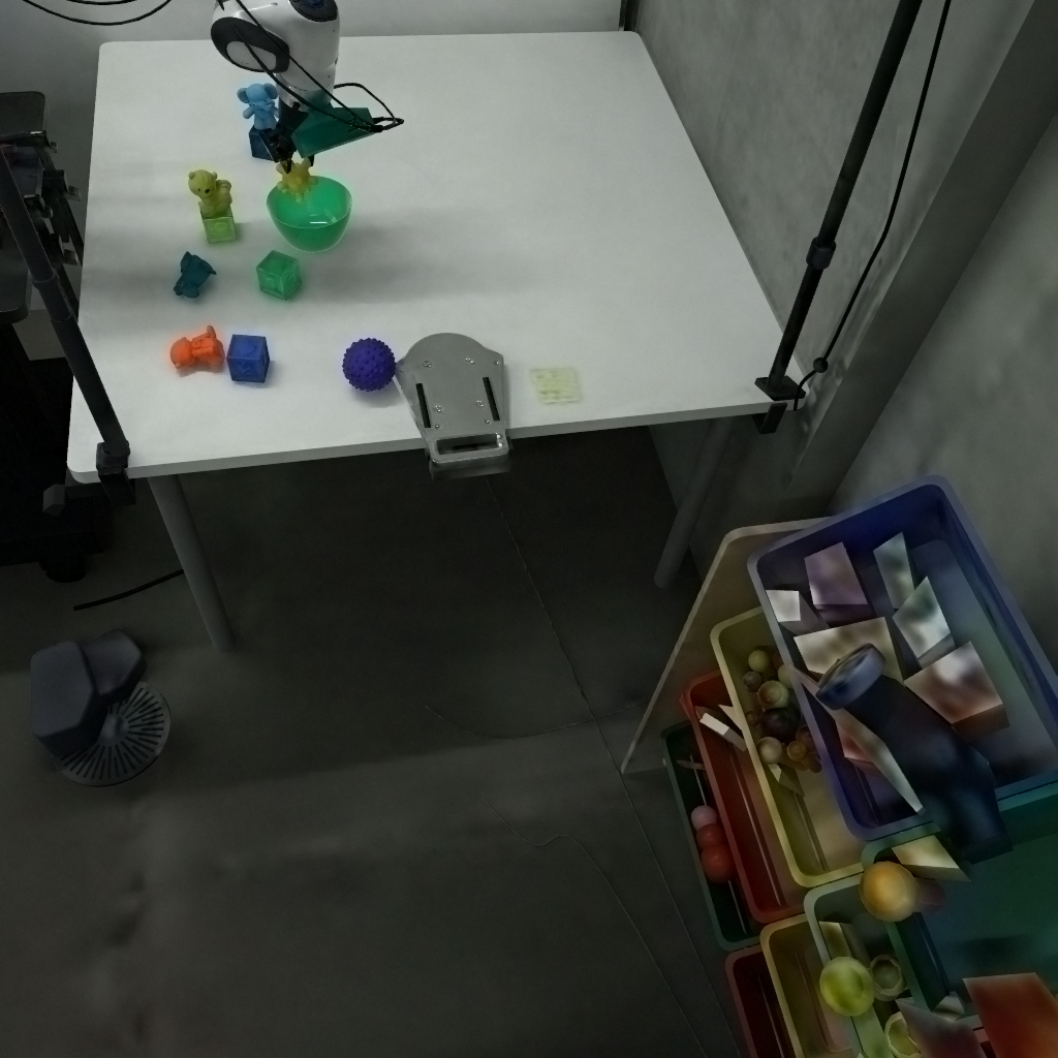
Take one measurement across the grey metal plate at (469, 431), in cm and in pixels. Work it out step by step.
True span: about 15.7 cm
Edges: (408, 410), (504, 398)
Span in pixels = sqrt((504 - 408)^2 + (410 - 398)^2) = 97 px
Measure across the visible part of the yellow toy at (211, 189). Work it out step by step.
True span: about 8.0 cm
Edges: (202, 169), (222, 211)
Span in pixels = sqrt((222 - 202)^2 + (211 - 169)^2) = 47 px
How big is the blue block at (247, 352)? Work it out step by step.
True span: about 7.5 cm
Edges: (246, 382), (249, 335)
Span in pixels = sqrt((249 - 246)^2 + (382 - 335)^2) = 47 px
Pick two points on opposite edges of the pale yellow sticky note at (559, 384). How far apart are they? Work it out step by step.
True span: about 7.0 cm
Edges: (535, 386), (576, 384)
Span in pixels = sqrt((576 - 535)^2 + (386 - 384)^2) = 41 px
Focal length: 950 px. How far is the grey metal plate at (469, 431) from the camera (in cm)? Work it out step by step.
Distance from the camera = focal length * true span / span in pixels = 950 * 15.7 / 97 = 153.8 cm
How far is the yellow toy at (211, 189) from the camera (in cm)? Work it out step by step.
Distance from the camera = focal length * true span / span in pixels = 950 * 8.0 / 47 = 161.7 cm
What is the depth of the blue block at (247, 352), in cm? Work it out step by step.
Distance from the camera = focal length * true span / span in pixels = 950 * 7.5 / 47 = 151.6 cm
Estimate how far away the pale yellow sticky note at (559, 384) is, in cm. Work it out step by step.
Distance from the camera = focal length * true span / span in pixels = 950 * 7.0 / 41 = 162.2 cm
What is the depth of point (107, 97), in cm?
197.0
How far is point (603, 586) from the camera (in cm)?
226.7
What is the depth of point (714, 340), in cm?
170.9
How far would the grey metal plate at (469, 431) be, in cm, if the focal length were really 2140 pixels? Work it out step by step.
Distance from the camera = focal length * true span / span in pixels = 2140 * 15.7 / 97 = 346.4 cm
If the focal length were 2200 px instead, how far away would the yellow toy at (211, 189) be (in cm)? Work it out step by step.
Distance from the camera = focal length * true span / span in pixels = 2200 * 8.0 / 47 = 374.5 cm
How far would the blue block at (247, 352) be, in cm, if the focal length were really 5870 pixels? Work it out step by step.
Distance from the camera = focal length * true span / span in pixels = 5870 * 7.5 / 47 = 936.7 cm
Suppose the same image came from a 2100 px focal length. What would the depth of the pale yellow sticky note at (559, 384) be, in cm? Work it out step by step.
Distance from the camera = focal length * true span / span in pixels = 2100 * 7.0 / 41 = 358.5 cm
